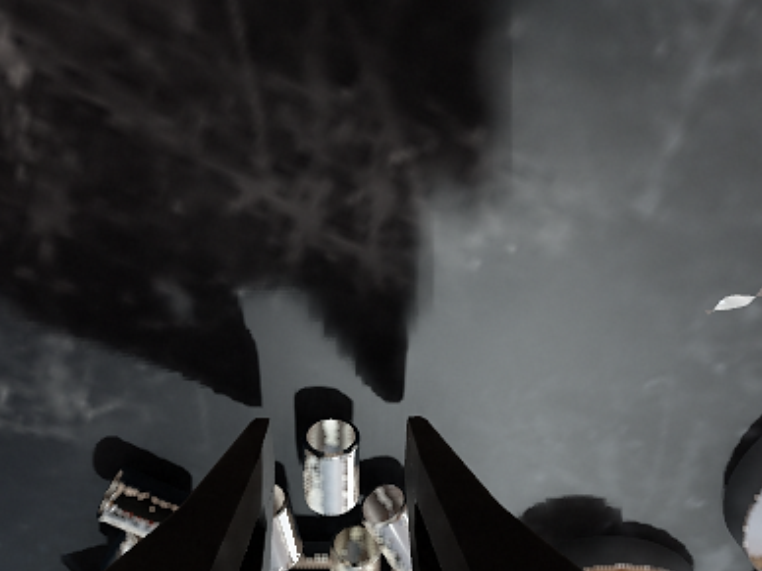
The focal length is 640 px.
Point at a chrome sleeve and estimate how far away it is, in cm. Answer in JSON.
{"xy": [330, 456], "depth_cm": 11.8}
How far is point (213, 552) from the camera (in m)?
0.071
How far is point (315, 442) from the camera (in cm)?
12.7
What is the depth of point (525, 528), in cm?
7.5
